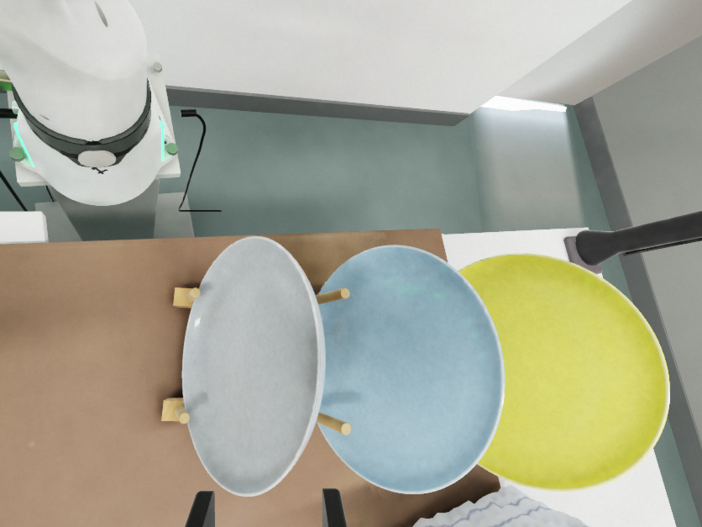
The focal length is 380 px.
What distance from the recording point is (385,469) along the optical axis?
306mm

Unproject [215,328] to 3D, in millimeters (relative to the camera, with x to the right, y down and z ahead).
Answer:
(-128, 60, 332)

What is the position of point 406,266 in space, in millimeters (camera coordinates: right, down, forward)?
(41, 2, 326)

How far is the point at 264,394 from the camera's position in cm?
27.1

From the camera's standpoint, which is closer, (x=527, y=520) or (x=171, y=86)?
(x=527, y=520)

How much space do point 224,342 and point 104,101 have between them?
0.223 m

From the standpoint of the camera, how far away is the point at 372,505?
0.420m

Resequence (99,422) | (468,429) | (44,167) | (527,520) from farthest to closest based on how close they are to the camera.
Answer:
(527,520) → (44,167) → (99,422) → (468,429)

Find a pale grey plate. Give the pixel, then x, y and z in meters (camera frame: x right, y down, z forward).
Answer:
(256, 431), at (-0.072, 0.122, 0.270)

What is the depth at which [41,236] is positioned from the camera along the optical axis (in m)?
0.311

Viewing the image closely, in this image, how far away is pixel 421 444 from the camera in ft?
0.968

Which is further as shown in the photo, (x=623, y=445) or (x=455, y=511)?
(x=455, y=511)

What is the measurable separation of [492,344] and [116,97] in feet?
1.111

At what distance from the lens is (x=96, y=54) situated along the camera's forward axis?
0.234m

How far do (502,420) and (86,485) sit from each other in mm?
361

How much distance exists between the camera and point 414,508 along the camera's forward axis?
0.445m

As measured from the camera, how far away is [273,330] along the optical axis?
0.905 feet

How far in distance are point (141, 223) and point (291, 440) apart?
0.574m
